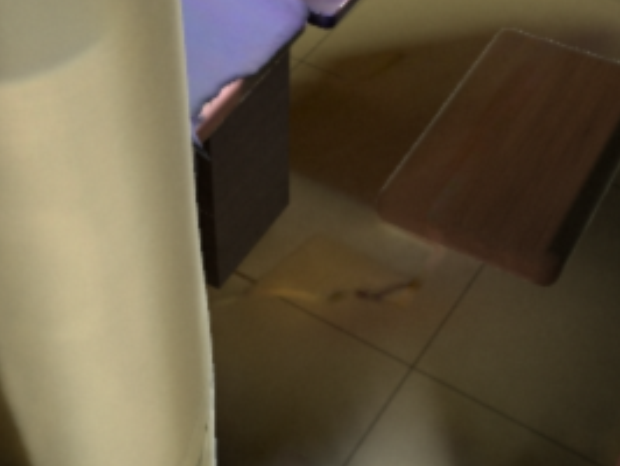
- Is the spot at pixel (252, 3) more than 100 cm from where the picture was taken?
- No.
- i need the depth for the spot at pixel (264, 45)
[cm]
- 81.0 cm.
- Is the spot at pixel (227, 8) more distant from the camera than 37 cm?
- Yes.
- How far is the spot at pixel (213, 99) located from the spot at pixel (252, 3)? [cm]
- 10.8 cm.
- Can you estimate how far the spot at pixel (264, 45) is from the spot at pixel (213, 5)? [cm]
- 5.4 cm.
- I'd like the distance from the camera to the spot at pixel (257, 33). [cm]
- 81.6 cm.
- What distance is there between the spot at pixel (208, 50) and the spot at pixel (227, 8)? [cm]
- 4.6 cm.
